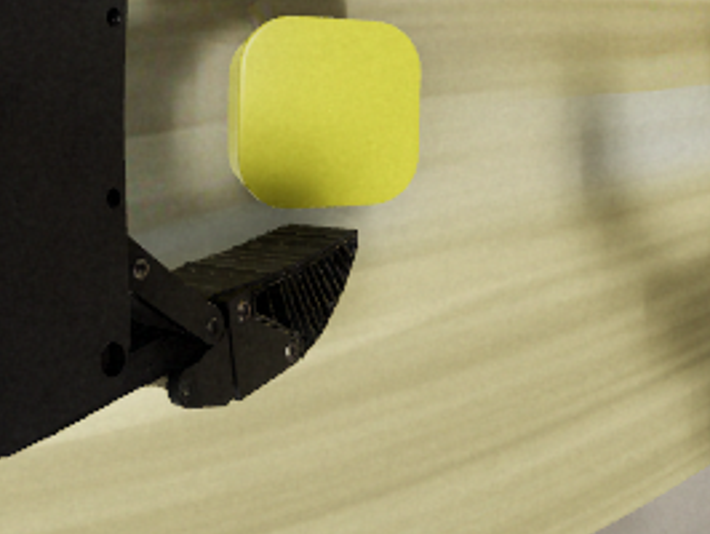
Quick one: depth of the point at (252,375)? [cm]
14.6 centimeters
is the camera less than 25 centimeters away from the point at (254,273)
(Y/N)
Y
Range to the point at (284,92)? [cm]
17.3 centimeters
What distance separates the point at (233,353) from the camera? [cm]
13.9 centimeters
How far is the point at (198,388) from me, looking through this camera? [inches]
5.0 inches
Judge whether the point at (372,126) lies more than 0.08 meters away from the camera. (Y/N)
Y
